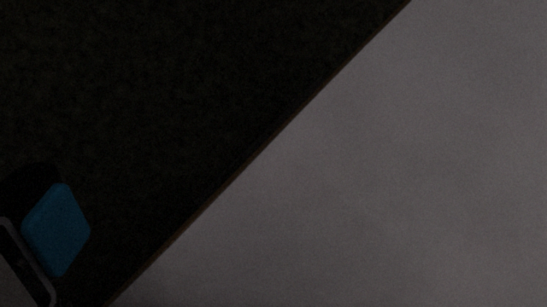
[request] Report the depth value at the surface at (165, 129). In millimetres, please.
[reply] 868 mm
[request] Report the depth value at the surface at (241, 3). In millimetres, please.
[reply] 887 mm
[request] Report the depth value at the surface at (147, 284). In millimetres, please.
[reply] 207 mm
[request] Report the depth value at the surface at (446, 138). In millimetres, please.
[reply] 232 mm
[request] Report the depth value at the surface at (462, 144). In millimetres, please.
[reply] 233 mm
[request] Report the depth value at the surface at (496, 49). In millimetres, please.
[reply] 235 mm
